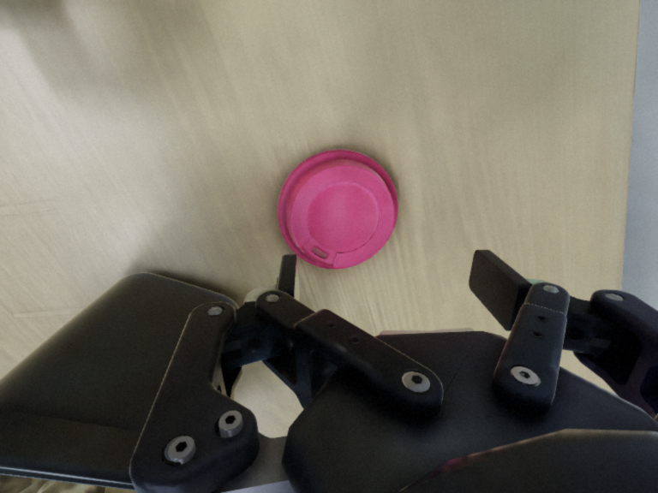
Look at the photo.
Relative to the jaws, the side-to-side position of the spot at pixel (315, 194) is 1.3 inches left.
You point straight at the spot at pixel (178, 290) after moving 5.4 inches left and 2.1 inches down.
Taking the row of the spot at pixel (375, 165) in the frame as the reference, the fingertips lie below it.
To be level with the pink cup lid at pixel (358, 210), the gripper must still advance 3.0 inches.
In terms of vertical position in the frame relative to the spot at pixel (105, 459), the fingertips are further up.
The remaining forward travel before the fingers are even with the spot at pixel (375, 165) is 3.5 inches.
